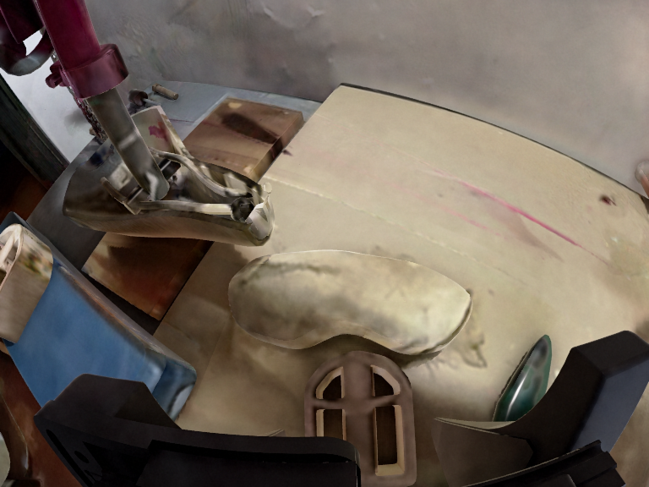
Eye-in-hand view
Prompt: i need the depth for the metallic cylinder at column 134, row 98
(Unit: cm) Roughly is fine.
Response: around 39 cm

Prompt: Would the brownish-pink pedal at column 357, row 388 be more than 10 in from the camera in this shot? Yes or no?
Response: no

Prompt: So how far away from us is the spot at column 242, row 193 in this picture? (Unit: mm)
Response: around 171 mm

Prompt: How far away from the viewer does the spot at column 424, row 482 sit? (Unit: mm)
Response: around 154 mm

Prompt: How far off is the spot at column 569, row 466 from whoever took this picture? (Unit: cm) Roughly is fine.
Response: around 3 cm

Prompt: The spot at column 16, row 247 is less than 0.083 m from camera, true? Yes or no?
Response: no

